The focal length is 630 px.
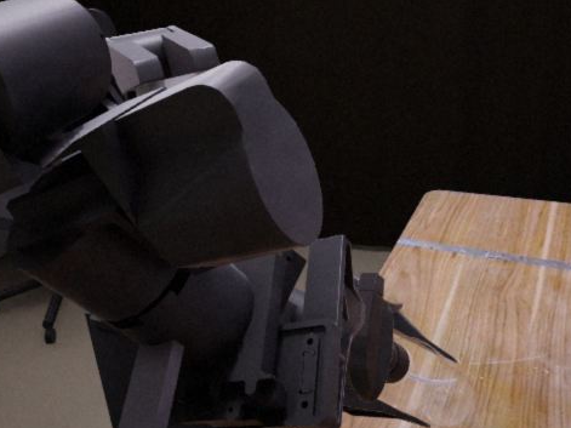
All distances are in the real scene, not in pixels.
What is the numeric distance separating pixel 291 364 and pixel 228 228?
4.49 inches

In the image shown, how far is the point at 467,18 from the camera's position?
2.160 meters

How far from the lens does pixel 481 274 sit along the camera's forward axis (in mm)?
925

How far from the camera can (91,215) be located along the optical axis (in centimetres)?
22.5

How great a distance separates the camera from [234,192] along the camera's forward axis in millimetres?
203

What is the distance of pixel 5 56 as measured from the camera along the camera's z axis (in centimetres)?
20.6

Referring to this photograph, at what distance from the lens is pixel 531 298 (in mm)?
863

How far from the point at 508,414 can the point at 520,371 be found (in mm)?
73

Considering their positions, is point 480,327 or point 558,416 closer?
point 558,416

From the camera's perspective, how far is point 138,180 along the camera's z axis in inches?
8.68

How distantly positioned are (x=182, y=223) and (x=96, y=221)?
3.4cm

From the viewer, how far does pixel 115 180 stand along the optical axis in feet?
0.707

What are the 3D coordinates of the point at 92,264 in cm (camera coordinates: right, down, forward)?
(-7.3, 1.9, 23.6)

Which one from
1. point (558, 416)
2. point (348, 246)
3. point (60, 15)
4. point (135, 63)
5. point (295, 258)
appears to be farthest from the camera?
point (558, 416)

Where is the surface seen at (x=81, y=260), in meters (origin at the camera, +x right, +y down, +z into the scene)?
(-0.076, 0.017, 0.233)

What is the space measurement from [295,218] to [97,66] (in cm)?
10.7

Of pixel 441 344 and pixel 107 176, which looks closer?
pixel 107 176
